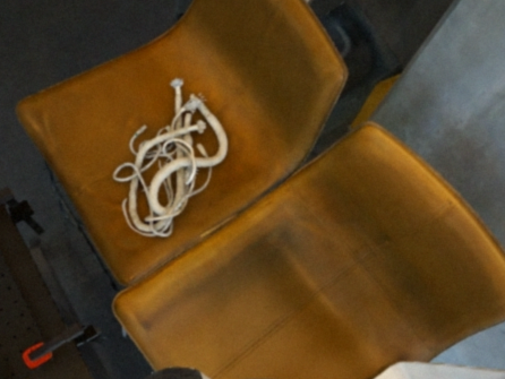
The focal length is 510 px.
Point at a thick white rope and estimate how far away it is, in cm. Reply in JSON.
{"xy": [173, 166], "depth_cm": 99.1}
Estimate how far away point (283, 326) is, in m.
0.960
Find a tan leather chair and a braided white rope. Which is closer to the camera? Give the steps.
Tan leather chair: pixel (273, 34), depth ≈ 89.5 cm
Braided white rope: pixel (156, 139), depth ≈ 102.7 cm
Compare the depths: 89.5 < 102.7
Closer to the camera: tan leather chair
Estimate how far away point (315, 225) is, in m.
0.987
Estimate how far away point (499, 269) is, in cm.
72.2
